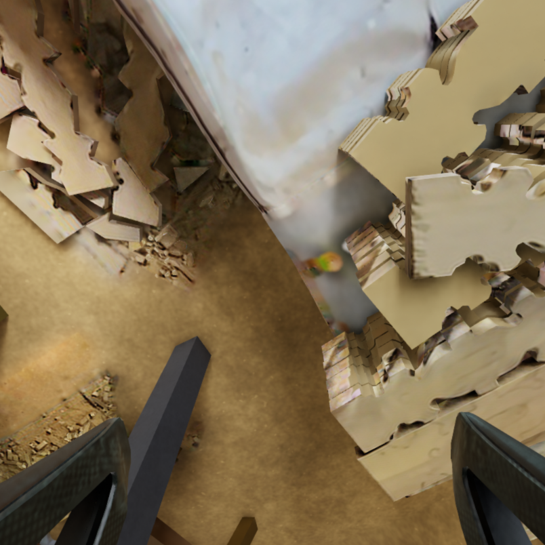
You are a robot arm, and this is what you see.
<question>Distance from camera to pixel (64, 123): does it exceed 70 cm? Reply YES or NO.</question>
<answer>NO</answer>
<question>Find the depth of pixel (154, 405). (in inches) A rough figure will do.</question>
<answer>Somewhere near 19 in.</answer>
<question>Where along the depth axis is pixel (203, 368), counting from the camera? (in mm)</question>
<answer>I'd say 586 mm.</answer>
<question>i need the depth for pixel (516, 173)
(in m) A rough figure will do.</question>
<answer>Its depth is about 0.22 m.</answer>
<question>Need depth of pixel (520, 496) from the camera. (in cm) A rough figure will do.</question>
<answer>6 cm from the camera.</answer>
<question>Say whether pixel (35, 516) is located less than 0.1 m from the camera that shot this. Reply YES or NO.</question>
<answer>YES</answer>
